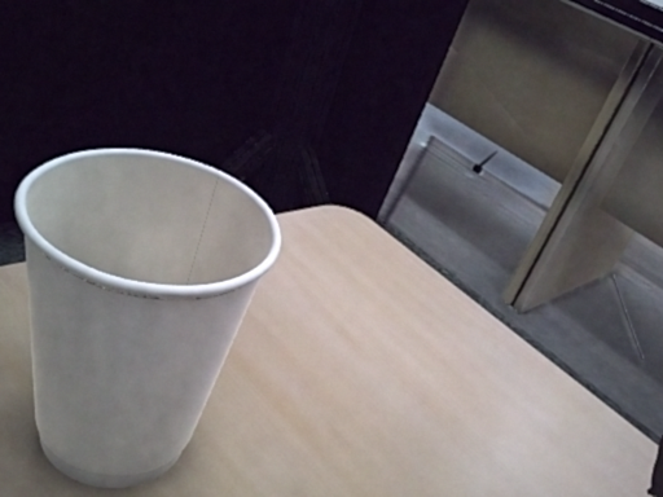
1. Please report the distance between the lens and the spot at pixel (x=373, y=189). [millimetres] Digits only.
1674
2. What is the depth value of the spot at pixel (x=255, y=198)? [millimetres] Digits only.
273
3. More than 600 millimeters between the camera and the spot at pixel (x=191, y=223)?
no
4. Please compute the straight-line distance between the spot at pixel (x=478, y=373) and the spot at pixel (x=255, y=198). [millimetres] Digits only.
198
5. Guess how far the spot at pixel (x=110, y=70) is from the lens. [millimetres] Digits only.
1497
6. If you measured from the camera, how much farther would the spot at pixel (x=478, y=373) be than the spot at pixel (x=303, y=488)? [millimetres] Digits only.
104
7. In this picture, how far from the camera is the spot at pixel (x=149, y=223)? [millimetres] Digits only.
292
